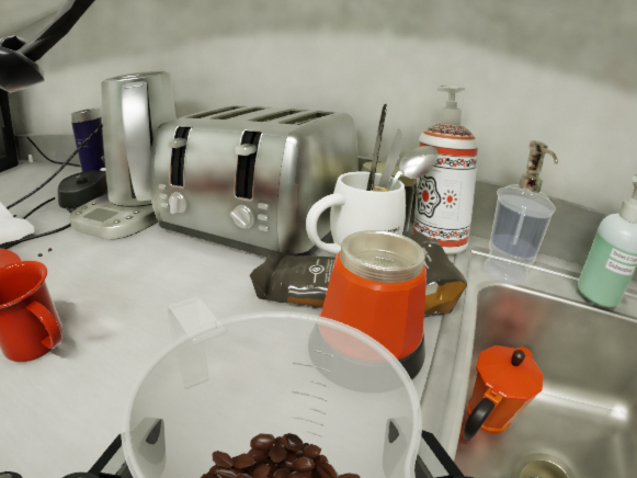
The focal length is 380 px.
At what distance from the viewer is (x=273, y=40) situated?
0.63 m

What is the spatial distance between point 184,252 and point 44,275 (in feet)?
0.74

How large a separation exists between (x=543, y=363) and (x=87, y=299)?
0.65 metres

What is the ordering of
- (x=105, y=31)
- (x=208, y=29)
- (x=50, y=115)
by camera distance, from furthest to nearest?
(x=50, y=115), (x=105, y=31), (x=208, y=29)

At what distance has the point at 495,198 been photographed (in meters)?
0.58

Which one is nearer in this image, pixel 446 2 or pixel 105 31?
pixel 446 2

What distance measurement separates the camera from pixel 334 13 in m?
0.57

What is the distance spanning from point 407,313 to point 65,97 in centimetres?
112.7

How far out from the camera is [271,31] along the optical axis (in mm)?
627

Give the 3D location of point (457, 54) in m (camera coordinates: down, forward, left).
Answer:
(-0.292, 0.530, -0.223)

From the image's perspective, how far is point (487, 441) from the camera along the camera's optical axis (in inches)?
17.52

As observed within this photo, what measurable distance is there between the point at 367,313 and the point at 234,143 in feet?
0.95

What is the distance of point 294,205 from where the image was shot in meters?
0.46

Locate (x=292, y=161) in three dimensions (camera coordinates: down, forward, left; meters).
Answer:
(-0.091, 0.444, 0.030)

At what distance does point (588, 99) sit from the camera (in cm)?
47.0

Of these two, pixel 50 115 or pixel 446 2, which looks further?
pixel 50 115

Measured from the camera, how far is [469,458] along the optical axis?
1.375 feet
